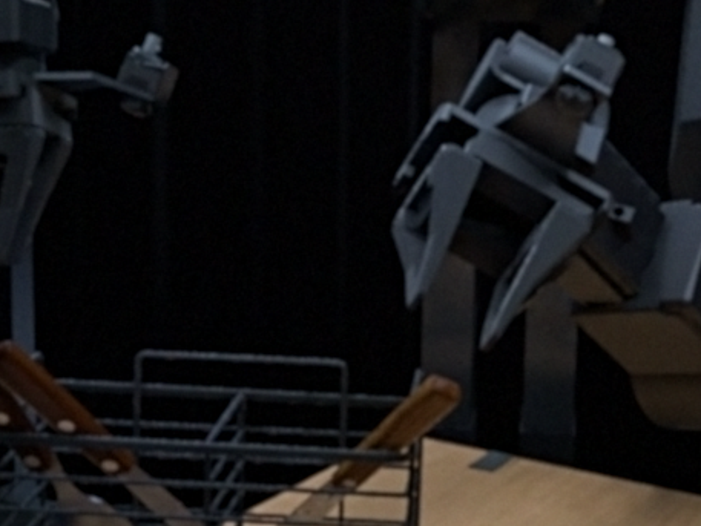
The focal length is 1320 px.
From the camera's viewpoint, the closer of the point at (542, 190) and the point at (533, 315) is the point at (542, 190).
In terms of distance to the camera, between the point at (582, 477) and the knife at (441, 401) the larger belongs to the point at (582, 477).
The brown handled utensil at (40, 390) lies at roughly 0.624 m from the camera.
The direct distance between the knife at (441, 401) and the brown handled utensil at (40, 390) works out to 0.184 m.
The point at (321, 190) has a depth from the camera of 2.188 m.
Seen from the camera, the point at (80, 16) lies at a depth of 2.406 m.
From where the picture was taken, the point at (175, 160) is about 2.307 m away.
